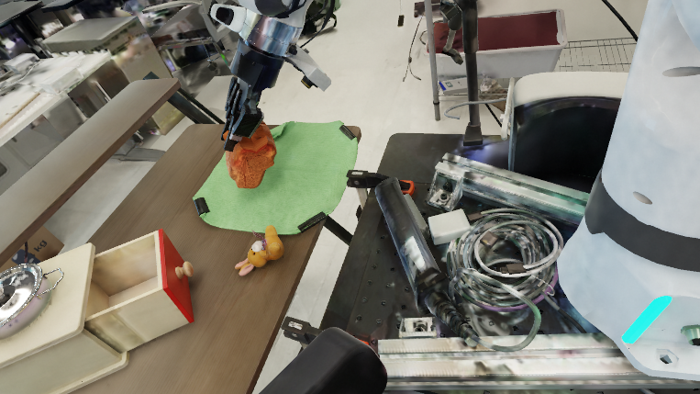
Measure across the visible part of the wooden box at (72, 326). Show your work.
True span ≈ 18.2 cm
Opposite edges: (43, 261), (97, 380)
Span in pixels = sqrt((97 - 43)^2 + (380 - 261)^2) = 131 px
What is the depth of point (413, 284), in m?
0.48
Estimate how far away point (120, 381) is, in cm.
53.6
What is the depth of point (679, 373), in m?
0.33
